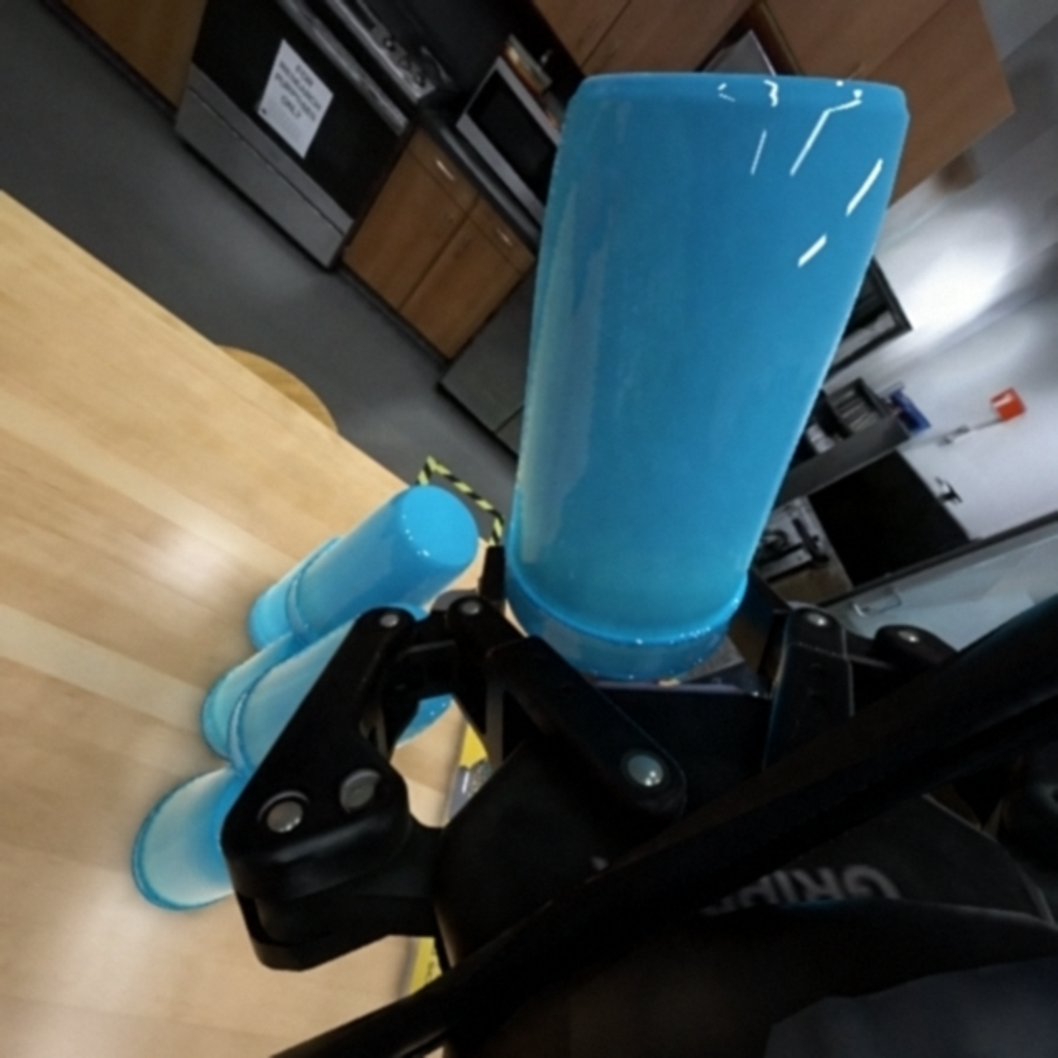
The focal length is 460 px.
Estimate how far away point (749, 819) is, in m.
0.04
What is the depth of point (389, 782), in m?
0.07
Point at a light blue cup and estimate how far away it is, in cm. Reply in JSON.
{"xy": [728, 207], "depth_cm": 6.2}
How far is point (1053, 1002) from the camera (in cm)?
2.8
